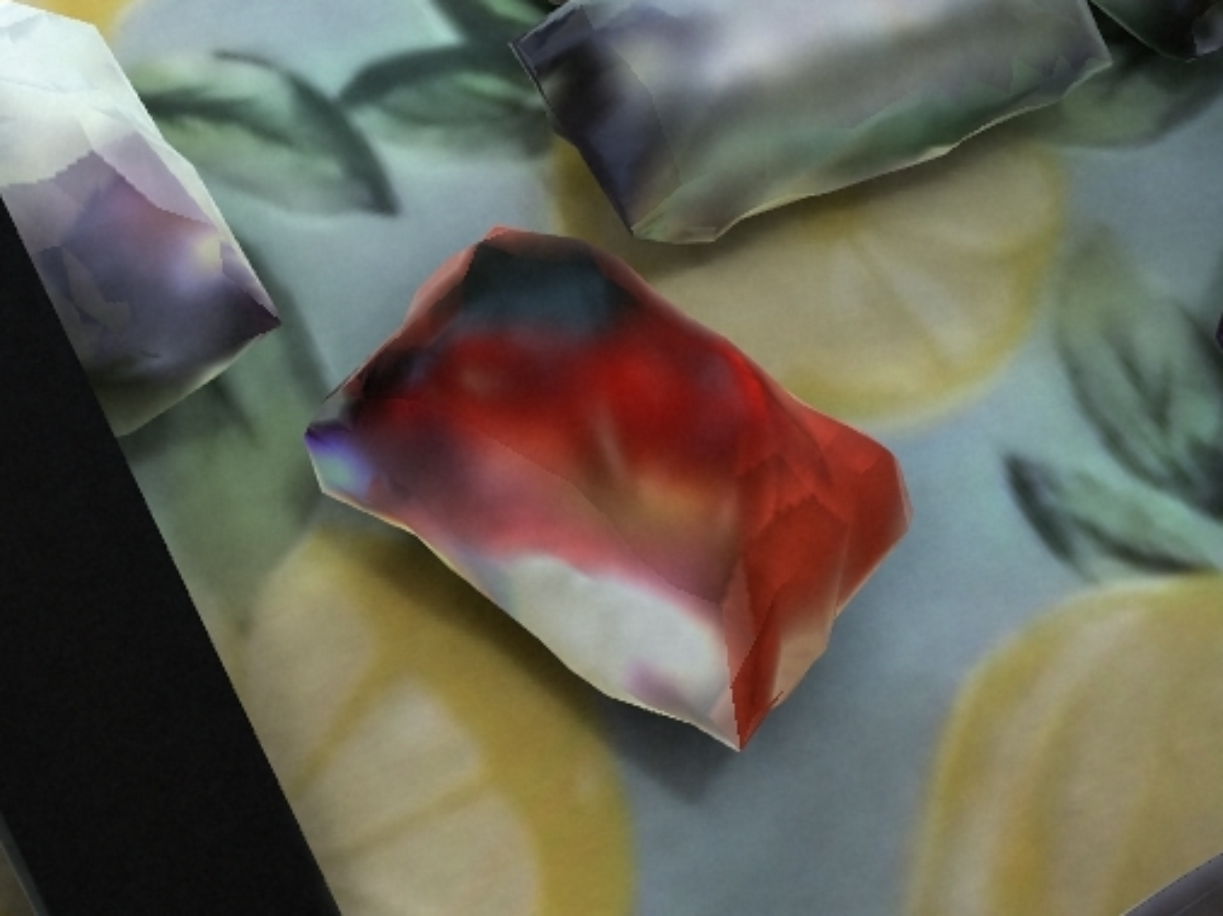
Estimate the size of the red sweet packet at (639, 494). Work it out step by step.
Actual span ≈ 5.7 cm
Endpoints: (403, 326), (831, 631)
Apparent span = √((831 − 403)² + (631 − 326)²) = 526 px
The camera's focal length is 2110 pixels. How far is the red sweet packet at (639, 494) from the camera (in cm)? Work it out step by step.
Distance = focal length × actual span ÷ apparent span = 2110 × 5.7 ÷ 526 = 22.9 cm
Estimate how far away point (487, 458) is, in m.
0.229
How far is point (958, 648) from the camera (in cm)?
25.3
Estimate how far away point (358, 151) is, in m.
0.285
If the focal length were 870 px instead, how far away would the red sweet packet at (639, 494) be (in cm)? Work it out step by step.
Distance = focal length × actual span ÷ apparent span = 870 × 5.7 ÷ 526 = 9.4 cm
